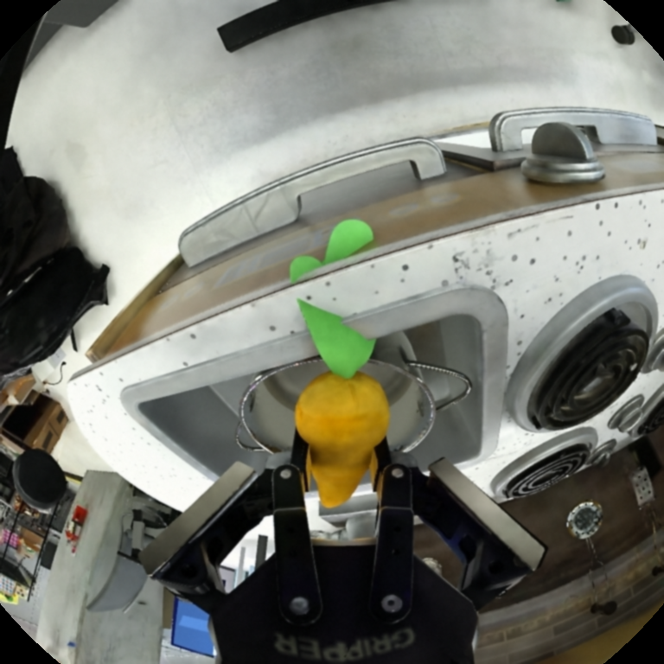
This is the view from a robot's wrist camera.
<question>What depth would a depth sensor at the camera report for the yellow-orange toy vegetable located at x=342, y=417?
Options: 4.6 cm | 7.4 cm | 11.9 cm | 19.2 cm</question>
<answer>11.9 cm</answer>
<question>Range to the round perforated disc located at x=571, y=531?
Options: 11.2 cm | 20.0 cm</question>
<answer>20.0 cm</answer>
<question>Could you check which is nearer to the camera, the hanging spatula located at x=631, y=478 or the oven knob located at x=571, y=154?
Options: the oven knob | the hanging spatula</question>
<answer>the oven knob</answer>
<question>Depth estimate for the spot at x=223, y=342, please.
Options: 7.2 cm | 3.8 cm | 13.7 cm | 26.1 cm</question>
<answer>13.7 cm</answer>
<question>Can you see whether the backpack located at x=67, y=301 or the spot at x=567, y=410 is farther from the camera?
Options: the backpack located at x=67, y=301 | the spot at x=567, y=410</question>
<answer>the backpack located at x=67, y=301</answer>
